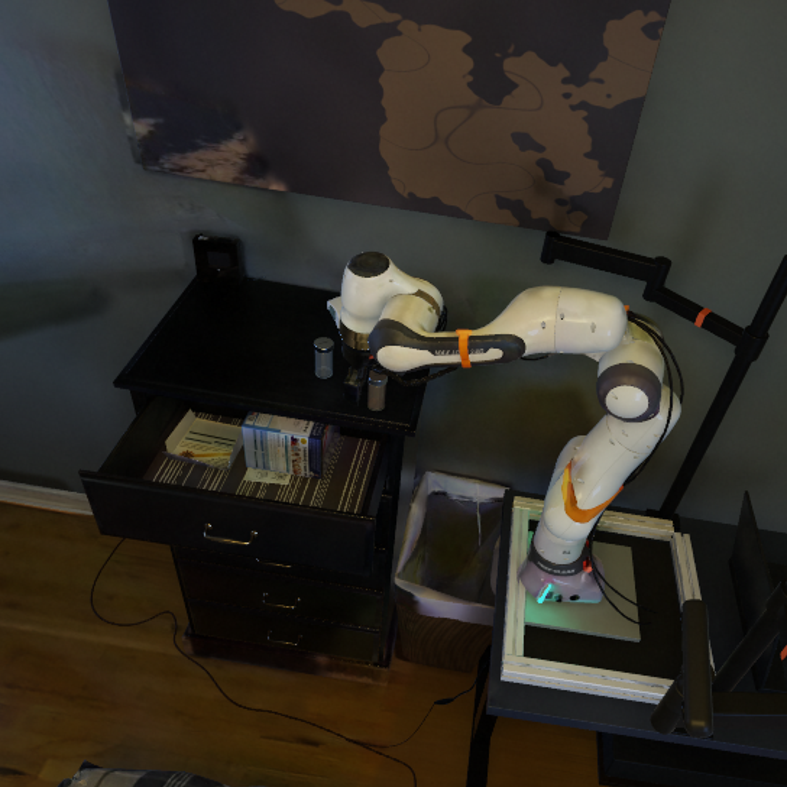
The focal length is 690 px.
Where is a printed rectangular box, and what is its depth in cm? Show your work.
Position in the image: (259, 431)
Opposite edges: (243, 438), (332, 453)
Size in pixels = √((332 - 243)² + (453 - 438)²) = 90 px
Real size ≈ 20.8 cm
Distance from the camera = focal length × real size / size in pixels = 690 × 20.8 / 90 = 159.5 cm
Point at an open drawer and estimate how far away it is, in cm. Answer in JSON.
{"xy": [339, 508], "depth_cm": 159.8}
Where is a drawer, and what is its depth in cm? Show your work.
Position in the image: (277, 628)
Opposite edges: (190, 615), (378, 645)
Size in pixels = √((378 - 190)² + (645 - 615)²) = 190 px
Real size ≈ 59.4 cm
Distance from the camera = focal length × real size / size in pixels = 690 × 59.4 / 190 = 215.7 cm
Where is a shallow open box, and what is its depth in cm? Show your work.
Position in the image: (206, 452)
Opposite edges: (172, 431), (236, 453)
Size in pixels = √((236 - 172)² + (453 - 431)²) = 68 px
Real size ≈ 17.0 cm
Distance from the camera = focal length × real size / size in pixels = 690 × 17.0 / 68 = 172.5 cm
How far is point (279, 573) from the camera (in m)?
1.963
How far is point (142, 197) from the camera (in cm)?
178.0
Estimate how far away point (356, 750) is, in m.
2.162
